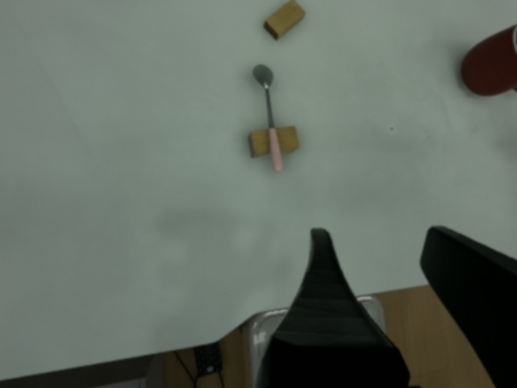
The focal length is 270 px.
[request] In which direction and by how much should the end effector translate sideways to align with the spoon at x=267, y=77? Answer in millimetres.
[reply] Left 48 millimetres
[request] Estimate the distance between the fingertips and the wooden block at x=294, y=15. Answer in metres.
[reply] 0.374 metres
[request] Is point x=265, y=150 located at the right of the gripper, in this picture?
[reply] No
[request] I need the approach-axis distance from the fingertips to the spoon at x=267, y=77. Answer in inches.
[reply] 10.5 inches
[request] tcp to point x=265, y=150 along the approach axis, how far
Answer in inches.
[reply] 8.9 inches
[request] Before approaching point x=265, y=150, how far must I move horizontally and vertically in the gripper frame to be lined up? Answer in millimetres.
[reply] Left 49 millimetres, down 22 millimetres
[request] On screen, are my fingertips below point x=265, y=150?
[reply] Yes
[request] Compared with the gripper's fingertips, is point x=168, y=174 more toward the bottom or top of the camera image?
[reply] Top
